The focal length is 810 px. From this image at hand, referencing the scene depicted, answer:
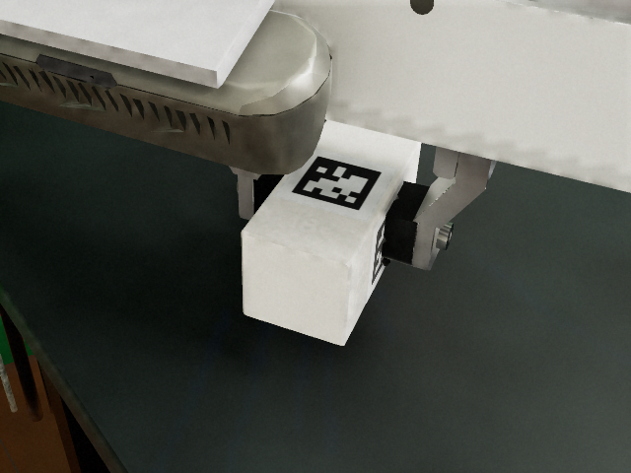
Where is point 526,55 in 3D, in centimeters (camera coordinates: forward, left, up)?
(16.8, -4.4, 3.8)

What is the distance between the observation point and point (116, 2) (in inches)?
5.68

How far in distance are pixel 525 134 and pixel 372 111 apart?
0.036m

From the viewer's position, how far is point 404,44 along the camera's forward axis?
0.582 feet

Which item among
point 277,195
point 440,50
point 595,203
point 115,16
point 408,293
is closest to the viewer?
point 115,16

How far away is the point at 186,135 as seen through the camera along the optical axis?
0.153m

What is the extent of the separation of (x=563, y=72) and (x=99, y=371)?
0.491 feet

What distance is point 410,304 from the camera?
0.840 feet

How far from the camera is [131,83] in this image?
145 millimetres

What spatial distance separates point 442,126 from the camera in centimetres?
18.5

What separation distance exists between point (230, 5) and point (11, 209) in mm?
179

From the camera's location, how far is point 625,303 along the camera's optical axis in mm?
259

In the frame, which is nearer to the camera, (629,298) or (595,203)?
(629,298)

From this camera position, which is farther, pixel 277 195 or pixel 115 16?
pixel 277 195

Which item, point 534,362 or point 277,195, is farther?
point 534,362

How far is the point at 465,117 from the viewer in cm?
18.2

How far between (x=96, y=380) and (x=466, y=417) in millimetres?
105

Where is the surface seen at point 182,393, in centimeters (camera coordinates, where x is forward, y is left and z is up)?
(22.7, 3.7, -4.4)

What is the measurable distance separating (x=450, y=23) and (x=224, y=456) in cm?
12.2

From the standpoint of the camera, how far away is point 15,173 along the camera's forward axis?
307mm

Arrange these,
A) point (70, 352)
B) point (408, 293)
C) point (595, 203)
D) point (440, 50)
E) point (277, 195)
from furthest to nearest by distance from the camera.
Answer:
point (595, 203), point (408, 293), point (70, 352), point (277, 195), point (440, 50)

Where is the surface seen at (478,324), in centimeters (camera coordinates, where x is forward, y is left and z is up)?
(25.0, -5.0, -2.7)
